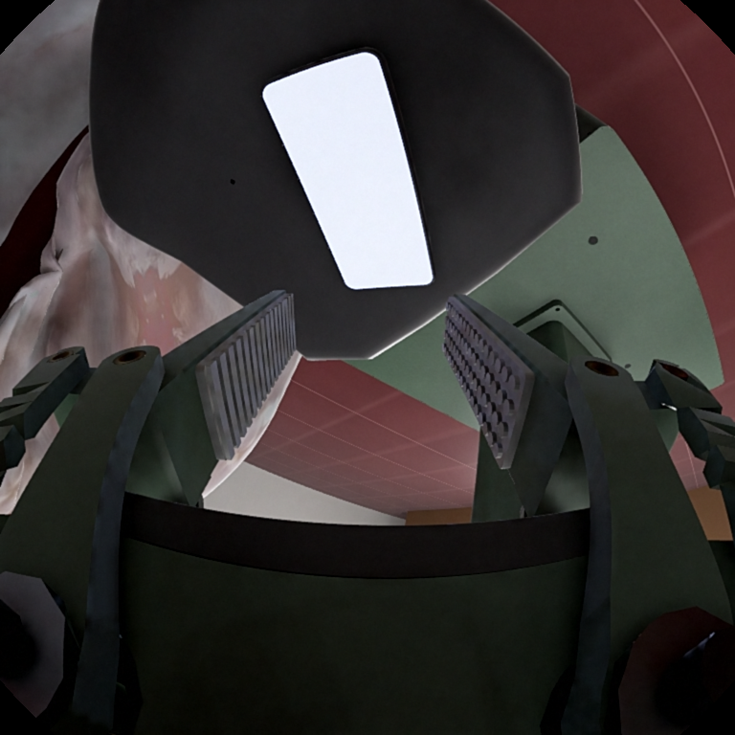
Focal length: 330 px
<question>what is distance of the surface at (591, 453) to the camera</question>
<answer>Roughly 0.028 metres.</answer>
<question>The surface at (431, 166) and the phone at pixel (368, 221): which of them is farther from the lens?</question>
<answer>The phone at pixel (368, 221).</answer>
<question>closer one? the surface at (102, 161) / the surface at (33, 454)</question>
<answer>The surface at (102, 161).</answer>
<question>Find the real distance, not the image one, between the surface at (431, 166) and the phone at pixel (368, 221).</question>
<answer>Roughly 0.053 metres.</answer>
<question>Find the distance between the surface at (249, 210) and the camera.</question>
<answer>Roughly 0.210 metres.</answer>
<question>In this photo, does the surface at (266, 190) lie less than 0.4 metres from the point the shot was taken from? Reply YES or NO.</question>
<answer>YES.</answer>
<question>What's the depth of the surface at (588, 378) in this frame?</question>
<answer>Roughly 0.039 metres.</answer>
